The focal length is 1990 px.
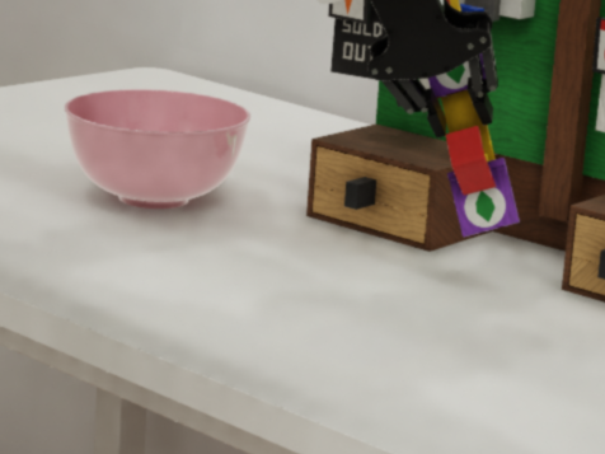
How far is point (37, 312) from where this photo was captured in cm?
134.0

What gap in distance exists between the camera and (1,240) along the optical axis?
1478 mm

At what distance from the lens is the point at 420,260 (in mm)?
1501

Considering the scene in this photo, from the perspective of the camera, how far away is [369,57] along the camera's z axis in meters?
1.55

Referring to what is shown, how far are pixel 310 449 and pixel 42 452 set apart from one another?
123.1 centimetres

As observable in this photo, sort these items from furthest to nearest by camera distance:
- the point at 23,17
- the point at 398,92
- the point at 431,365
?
the point at 23,17 > the point at 398,92 > the point at 431,365

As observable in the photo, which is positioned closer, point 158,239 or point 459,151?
point 459,151

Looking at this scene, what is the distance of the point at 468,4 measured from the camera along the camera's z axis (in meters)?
1.52

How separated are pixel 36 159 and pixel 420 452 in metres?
0.67

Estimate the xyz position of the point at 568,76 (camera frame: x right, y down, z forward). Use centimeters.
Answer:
(20.0, -11.3, 149.1)

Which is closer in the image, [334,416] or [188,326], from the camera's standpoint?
[334,416]

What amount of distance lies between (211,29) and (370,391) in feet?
2.91

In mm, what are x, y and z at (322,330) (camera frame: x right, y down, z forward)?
(13, 69, 1333)

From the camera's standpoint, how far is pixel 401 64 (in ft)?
4.51

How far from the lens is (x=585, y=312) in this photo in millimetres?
1407

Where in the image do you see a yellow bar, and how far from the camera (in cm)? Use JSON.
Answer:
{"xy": [474, 165], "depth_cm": 139.4}

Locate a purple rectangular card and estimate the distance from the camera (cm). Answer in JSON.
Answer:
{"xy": [474, 213], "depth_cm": 140.7}

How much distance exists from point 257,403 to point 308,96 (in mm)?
802

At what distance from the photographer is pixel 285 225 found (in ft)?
5.14

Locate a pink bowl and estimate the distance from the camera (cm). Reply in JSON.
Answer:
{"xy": [139, 159], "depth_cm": 153.2}
